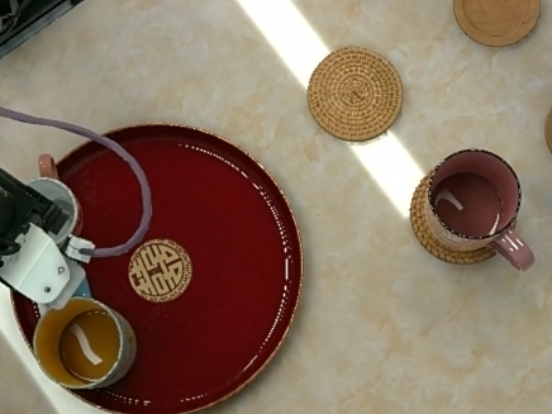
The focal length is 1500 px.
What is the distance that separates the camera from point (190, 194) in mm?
1566

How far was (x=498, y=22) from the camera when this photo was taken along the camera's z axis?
1.573m

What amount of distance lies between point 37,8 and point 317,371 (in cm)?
48.0

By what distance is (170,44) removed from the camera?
1591 mm

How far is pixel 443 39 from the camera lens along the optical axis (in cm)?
157.9

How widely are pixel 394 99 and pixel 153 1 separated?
0.910ft

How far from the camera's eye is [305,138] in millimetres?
1571

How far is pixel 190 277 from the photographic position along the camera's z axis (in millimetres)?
1554

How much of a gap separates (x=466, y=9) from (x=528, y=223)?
235 millimetres

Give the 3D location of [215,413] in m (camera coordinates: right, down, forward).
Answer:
(-0.061, 0.209, 1.538)

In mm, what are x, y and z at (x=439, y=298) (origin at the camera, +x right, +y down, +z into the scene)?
(168, 93, 1543)

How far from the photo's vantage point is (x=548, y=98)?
156.5cm

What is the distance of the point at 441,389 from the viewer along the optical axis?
1.530 meters

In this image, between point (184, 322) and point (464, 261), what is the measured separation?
11.55 inches
